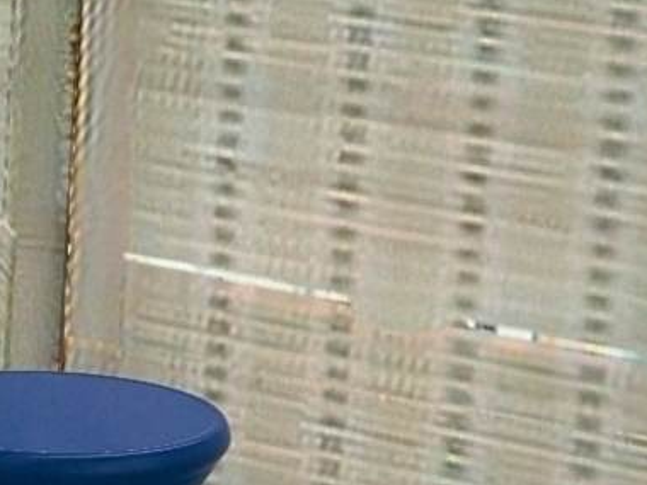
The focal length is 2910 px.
- the spot at (5, 451) observed depth: 14.9 in
- camera depth of the spot at (145, 443): 15.2 in
- the spot at (113, 463) range from camera: 14.9 in
- distance from camera to the spot at (171, 417): 15.8 in
- the spot at (183, 462) camera range: 15.2 in
- distance camera to the spot at (181, 416): 15.8 in
- sensor-to-spot at (84, 460) distance: 14.9 in
